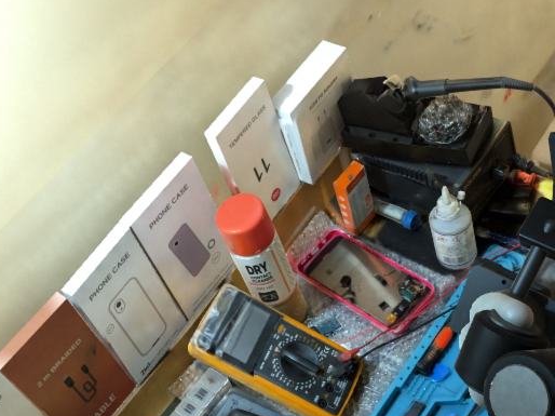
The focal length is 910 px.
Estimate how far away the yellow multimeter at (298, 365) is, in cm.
100.3
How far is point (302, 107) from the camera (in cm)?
104.2
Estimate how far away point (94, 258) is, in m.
0.910
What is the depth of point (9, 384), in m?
0.878
